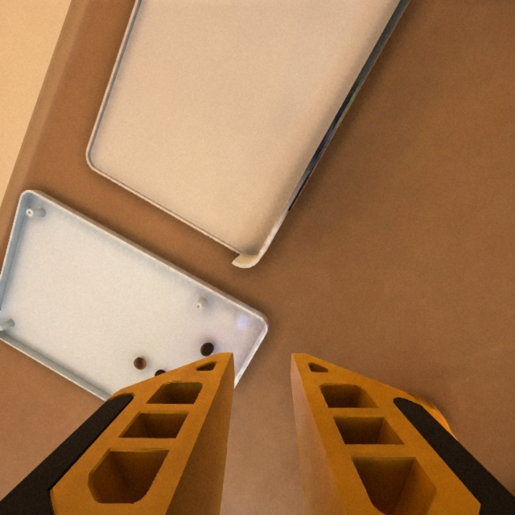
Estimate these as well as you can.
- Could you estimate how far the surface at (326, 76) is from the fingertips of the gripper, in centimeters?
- Looks like 13.3 cm.
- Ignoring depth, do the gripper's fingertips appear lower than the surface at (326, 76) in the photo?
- Yes.
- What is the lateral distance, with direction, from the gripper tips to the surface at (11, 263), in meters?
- About 0.167 m left.
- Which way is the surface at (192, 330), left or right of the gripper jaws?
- Easy: left.
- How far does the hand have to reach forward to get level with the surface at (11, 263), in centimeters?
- Looks like 8.6 cm.
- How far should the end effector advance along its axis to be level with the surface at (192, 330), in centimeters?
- Still 6.1 cm.
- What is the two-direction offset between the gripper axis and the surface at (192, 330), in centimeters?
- Go 4.3 cm left and 3.8 cm down.
